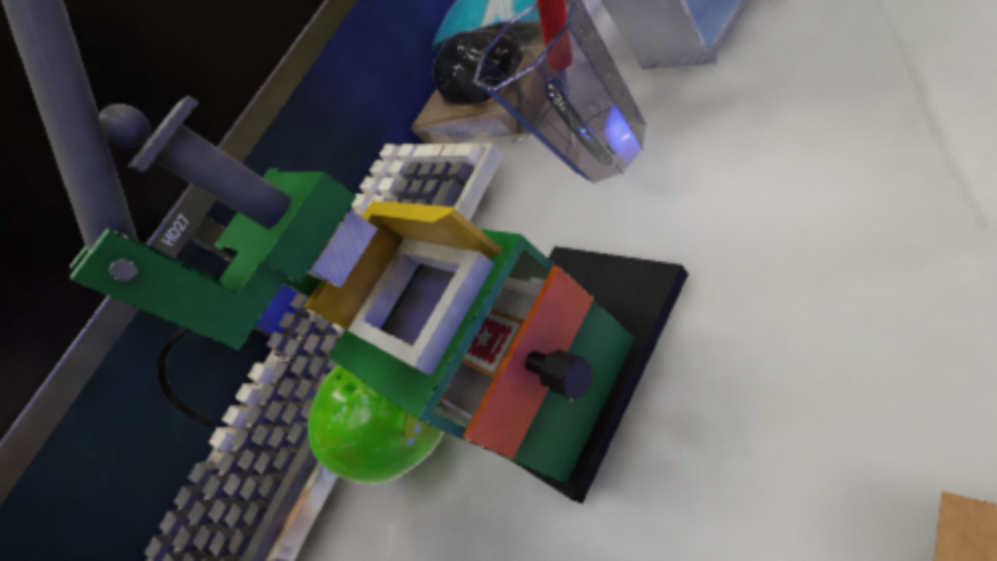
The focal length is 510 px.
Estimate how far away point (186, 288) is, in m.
0.153
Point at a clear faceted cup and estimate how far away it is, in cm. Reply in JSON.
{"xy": [558, 74], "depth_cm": 29.5}
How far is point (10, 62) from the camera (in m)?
0.258
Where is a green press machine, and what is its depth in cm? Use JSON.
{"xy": [390, 304], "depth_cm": 23.9}
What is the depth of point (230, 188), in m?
0.163
